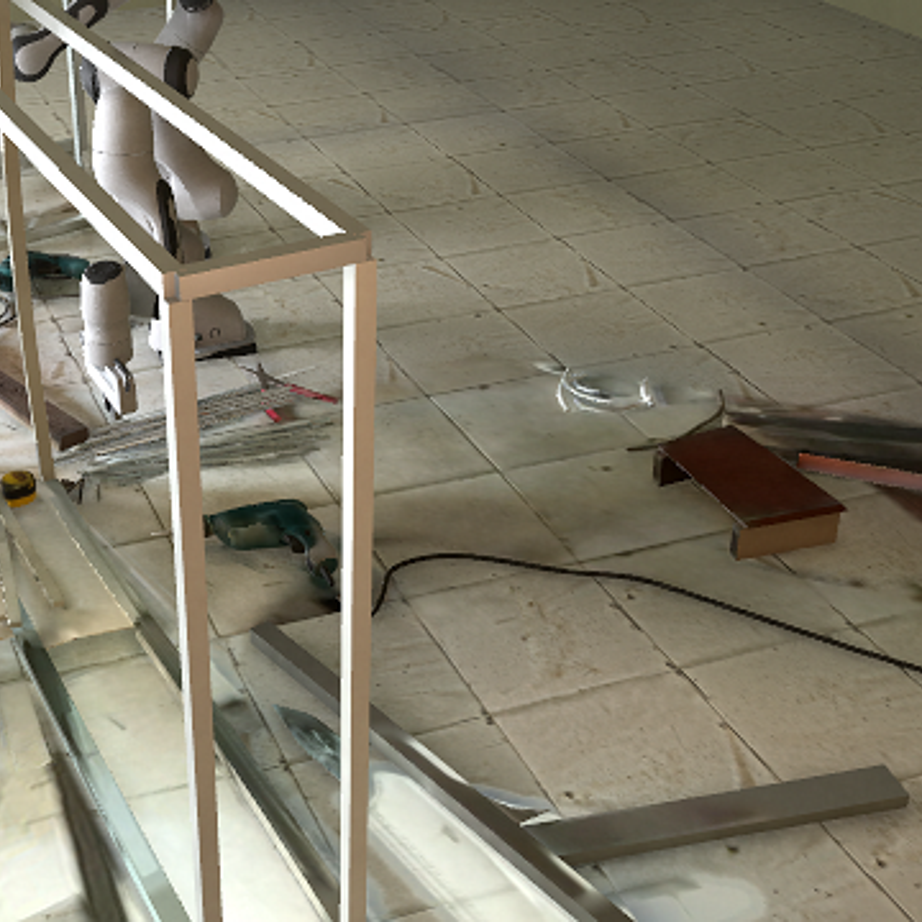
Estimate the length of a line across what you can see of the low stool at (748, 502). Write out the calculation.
Actual size ≈ 31.0 cm
Opposite edges: (664, 440), (811, 548)
Size in the image = √((811 − 664)² + (548 − 440)²) = 182 px
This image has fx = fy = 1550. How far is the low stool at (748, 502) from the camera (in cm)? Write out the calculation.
Distance = focal length × actual size ÷ size in the image = 1550 × 31.0 ÷ 182 = 264.0 cm
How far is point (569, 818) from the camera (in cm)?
201.3
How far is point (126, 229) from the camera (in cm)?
141.0
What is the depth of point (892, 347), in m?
3.174
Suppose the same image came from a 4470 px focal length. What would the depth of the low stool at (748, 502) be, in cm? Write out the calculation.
Distance = focal length × actual size ÷ size in the image = 4470 × 31.0 ÷ 182 = 761.4 cm
